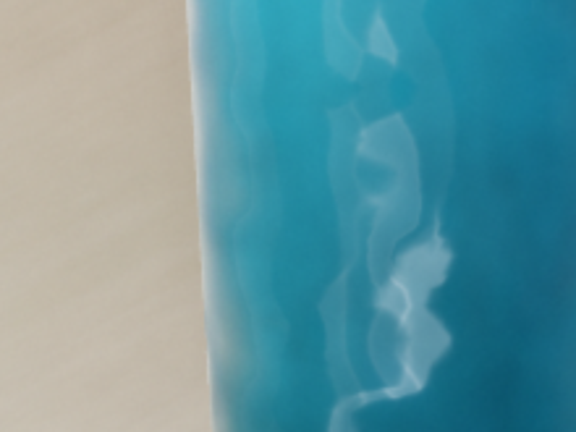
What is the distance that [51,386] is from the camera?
0.640ft

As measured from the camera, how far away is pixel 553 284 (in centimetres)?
8.0

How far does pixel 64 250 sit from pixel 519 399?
12.4 centimetres

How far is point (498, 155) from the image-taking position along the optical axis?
0.075 meters

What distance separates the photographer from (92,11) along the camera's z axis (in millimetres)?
174

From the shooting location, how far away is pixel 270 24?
3.02 inches

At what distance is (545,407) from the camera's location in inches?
3.25

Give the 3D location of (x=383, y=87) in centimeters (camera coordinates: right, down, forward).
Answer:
(0.8, -1.0, 7.4)

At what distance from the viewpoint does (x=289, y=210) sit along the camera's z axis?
0.080 metres

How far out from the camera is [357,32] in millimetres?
73

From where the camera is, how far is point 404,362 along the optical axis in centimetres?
8.0

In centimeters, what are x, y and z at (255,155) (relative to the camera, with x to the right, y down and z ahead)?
(-0.3, -0.5, 8.1)

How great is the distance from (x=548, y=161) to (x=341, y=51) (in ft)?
0.065

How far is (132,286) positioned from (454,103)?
12.4cm

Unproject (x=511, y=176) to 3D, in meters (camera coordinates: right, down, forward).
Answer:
(0.019, -0.003, 0.076)

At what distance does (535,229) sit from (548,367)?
1.3cm
